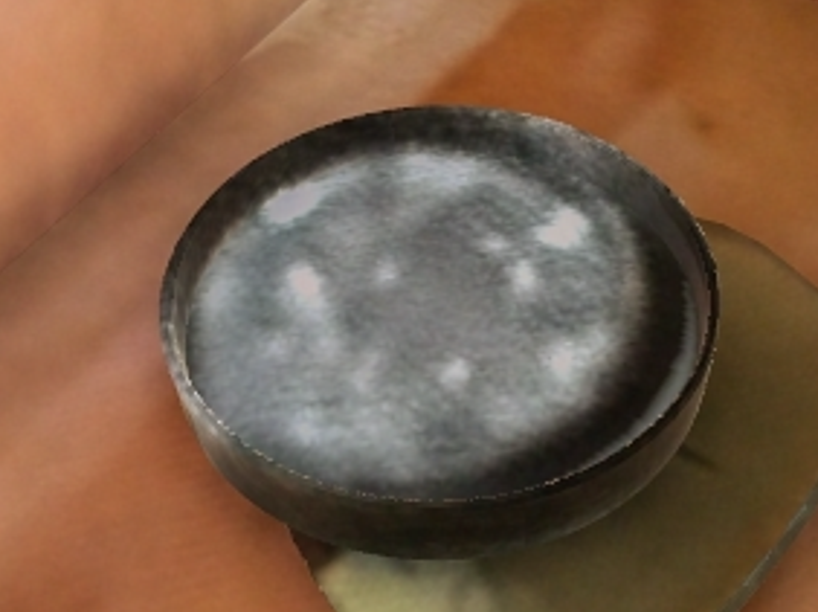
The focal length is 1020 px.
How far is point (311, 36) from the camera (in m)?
0.241
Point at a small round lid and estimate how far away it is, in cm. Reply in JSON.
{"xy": [523, 340], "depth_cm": 17.6}
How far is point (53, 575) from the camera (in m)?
0.151
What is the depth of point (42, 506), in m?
0.158
